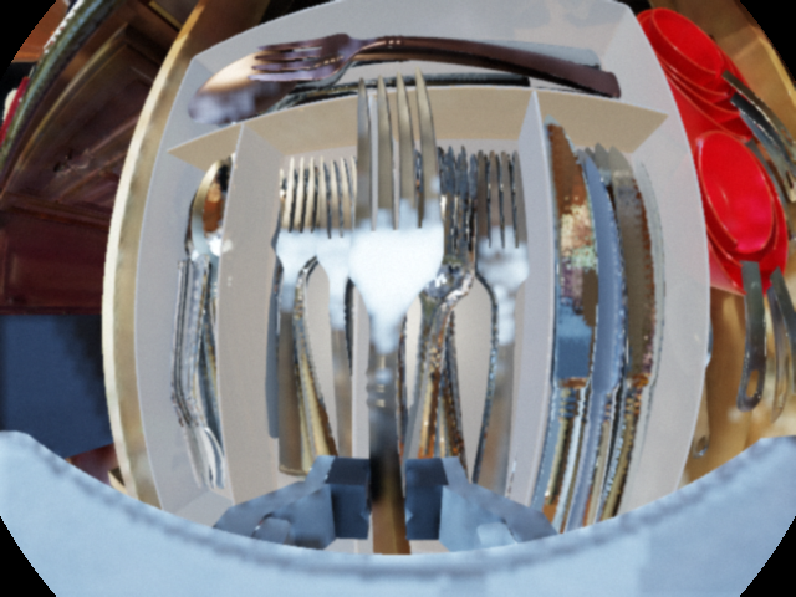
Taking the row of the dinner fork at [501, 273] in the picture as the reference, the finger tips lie below it.
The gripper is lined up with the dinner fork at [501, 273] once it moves 1.9 inches to the right and 2.5 inches up.
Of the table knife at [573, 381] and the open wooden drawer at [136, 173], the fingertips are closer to the table knife.
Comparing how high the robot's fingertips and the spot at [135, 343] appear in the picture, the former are lower.
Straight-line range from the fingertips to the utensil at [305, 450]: 3.7 inches.
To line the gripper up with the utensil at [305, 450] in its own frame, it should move 1.9 inches to the left and 1.2 inches down.
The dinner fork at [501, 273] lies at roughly 5.2 inches from the camera.
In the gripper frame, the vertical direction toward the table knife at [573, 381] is up.
